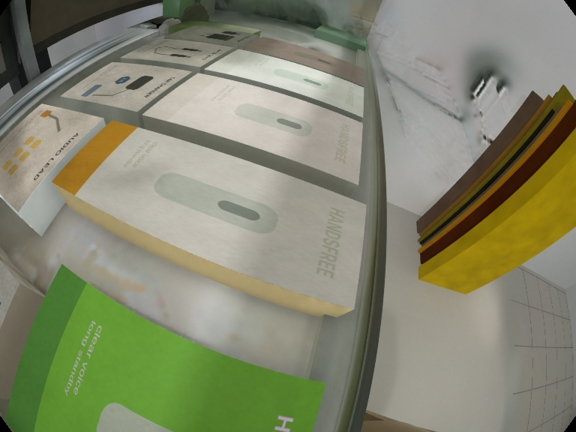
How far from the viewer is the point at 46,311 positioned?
0.223 feet

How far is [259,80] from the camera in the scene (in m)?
0.218

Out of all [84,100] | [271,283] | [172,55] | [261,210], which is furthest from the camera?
[172,55]

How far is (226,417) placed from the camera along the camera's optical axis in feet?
0.230

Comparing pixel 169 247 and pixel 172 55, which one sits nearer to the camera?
pixel 169 247

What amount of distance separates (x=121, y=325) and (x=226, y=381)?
51mm

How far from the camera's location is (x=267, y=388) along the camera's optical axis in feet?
0.265

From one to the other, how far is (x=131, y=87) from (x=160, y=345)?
22.1 cm

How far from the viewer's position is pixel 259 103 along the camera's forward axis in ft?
0.628

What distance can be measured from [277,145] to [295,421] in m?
0.162

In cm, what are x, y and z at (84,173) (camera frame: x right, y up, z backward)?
(-13.2, 2.8, -11.6)

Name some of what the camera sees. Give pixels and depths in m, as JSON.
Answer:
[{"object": "flat carton", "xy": [302, 53], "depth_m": 0.300}, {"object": "boxed headset", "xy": [235, 238], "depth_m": 0.118}]

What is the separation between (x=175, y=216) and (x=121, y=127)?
0.099m

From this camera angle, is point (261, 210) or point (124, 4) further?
point (124, 4)

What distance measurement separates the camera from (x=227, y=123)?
16.7 centimetres

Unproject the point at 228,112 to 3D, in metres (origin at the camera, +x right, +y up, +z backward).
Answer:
(-0.047, 0.083, -0.176)

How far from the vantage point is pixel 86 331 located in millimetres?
72

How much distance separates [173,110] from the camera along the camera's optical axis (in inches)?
6.50
